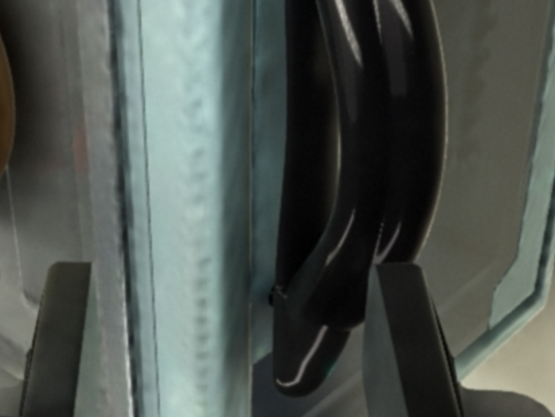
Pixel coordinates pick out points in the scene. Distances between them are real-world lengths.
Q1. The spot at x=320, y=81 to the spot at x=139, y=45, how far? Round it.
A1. 4 centimeters.

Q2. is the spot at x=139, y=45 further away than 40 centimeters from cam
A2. No.

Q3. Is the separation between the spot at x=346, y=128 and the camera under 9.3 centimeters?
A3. No.

